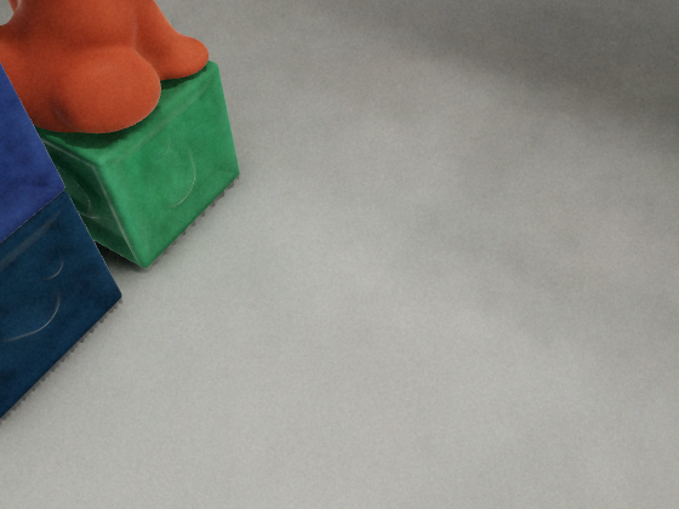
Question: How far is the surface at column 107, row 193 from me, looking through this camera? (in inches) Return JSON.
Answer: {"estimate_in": 7.9}

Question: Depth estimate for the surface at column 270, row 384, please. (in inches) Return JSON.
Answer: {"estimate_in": 8.2}

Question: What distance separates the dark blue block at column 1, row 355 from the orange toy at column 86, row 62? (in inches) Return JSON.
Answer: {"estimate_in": 3.4}

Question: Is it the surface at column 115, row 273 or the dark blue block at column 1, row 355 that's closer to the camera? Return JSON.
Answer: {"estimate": "dark blue block at column 1, row 355"}

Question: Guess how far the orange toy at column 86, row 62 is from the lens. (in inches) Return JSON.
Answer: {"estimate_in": 7.1}

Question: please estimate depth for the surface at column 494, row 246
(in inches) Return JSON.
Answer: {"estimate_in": 9.3}

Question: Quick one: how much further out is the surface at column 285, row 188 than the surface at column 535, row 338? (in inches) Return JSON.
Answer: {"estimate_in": 1.6}

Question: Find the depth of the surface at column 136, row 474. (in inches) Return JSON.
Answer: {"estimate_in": 7.6}

